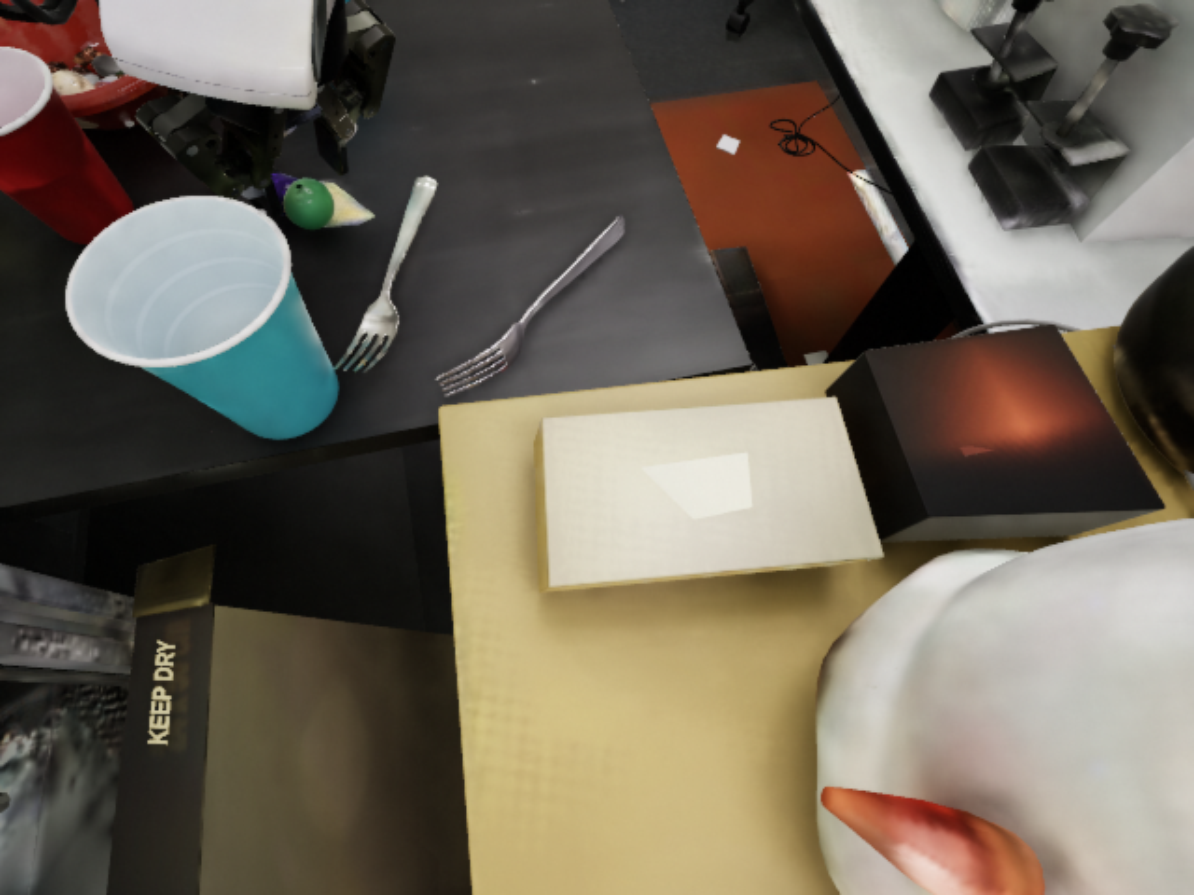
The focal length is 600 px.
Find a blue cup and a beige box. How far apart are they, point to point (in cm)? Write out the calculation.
Blue cup: at (168, 291), depth ≈ 31.6 cm
Beige box: at (793, 483), depth ≈ 29.7 cm
Difference in the image plane ≈ 33.7 cm
Depth difference = 31.6 - 29.7 = 1.9 cm
Distance = √(difference in the image plane² + depth difference²) = √(33.7² + 1.9²) = 33.8 cm
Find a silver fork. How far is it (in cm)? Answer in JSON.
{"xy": [381, 319], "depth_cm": 40.5}
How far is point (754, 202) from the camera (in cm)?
145.2
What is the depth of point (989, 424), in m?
0.304
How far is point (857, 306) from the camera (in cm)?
134.0
